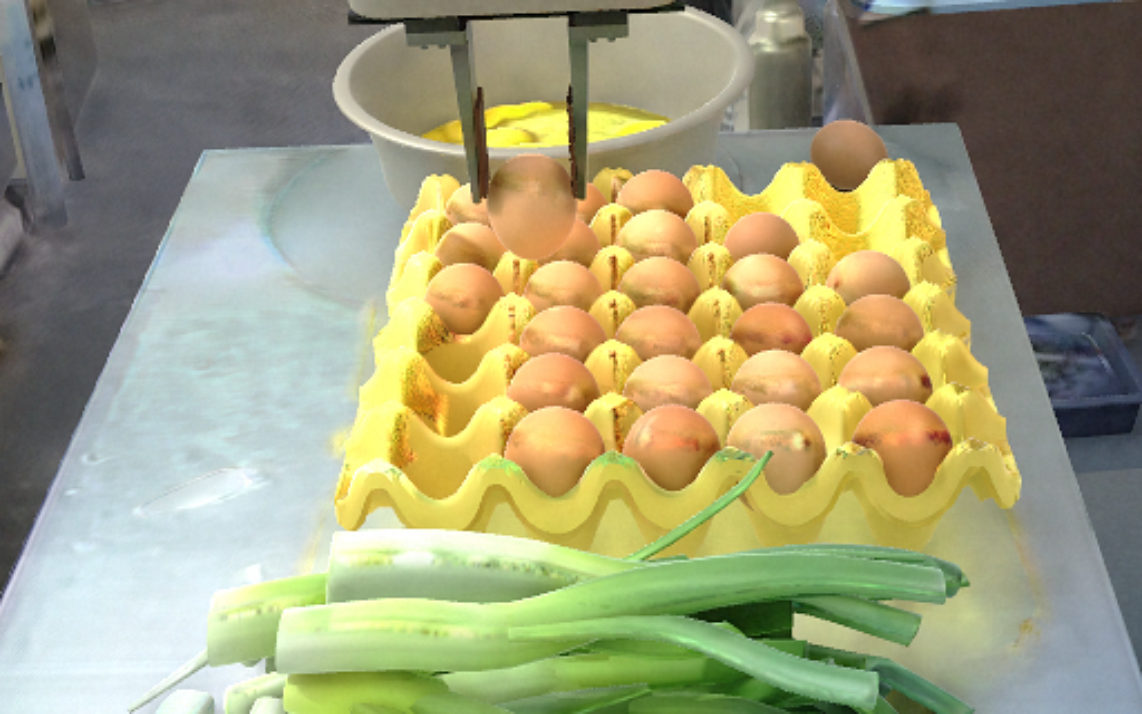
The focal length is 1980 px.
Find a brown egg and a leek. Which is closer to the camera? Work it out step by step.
Brown egg: pixel (540, 193), depth ~ 92.5 cm
Leek: pixel (253, 637), depth ~ 76.6 cm
Depths: 76.6 < 92.5
Answer: leek
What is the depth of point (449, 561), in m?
0.730
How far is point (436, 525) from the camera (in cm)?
86.2
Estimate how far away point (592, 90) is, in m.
1.300
